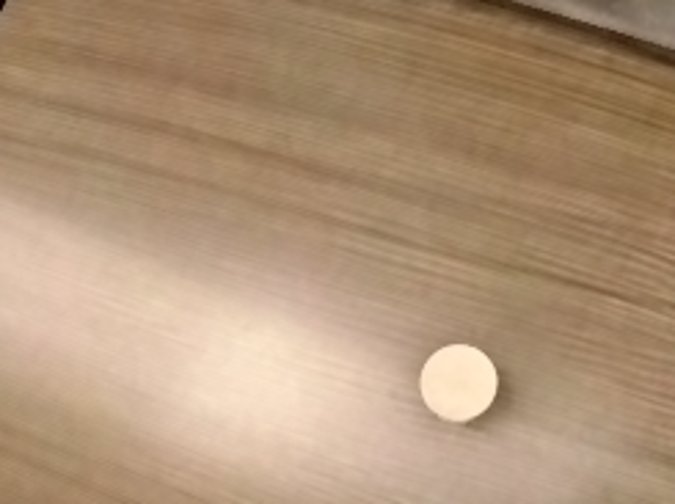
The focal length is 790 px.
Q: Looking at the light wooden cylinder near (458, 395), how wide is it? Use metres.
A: The physical width of the light wooden cylinder near (458, 395) comes out to 0.029 m.
